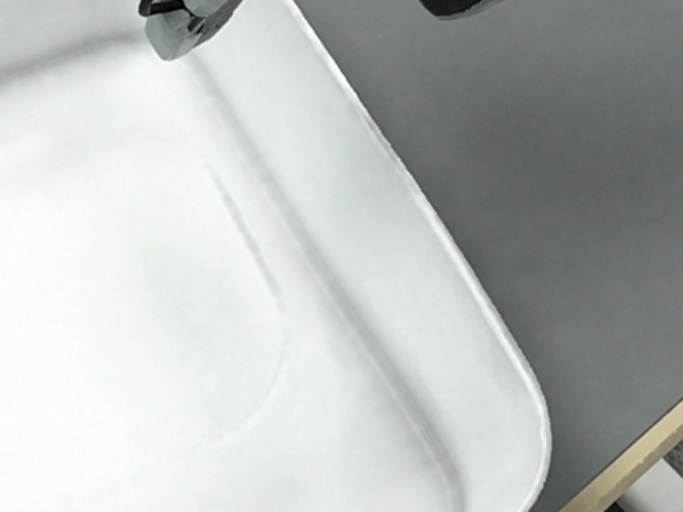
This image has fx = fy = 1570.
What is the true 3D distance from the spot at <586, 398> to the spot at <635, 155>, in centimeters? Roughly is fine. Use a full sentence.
The straight-line distance between the spot at <586, 398> and the spot at <635, 155> is 12 cm.
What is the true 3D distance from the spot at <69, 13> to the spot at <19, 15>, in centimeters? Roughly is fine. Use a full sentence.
The straight-line distance between the spot at <69, 13> and the spot at <19, 15> is 2 cm.
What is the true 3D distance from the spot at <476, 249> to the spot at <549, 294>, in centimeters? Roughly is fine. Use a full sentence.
The straight-line distance between the spot at <476, 249> and the spot at <549, 294> is 3 cm.
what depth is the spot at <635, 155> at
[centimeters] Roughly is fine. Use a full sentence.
From the lens, the spot at <635, 155> is about 66 cm away.
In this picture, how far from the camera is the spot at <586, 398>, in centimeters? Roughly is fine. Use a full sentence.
Looking through the camera, the spot at <586, 398> is about 60 cm away.
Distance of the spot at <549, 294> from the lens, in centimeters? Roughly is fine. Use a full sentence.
The range from the camera to the spot at <549, 294> is 62 cm.
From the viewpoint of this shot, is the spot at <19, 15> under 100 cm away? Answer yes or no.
Yes.
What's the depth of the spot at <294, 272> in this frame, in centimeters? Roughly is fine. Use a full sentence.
Looking through the camera, the spot at <294, 272> is about 61 cm away.
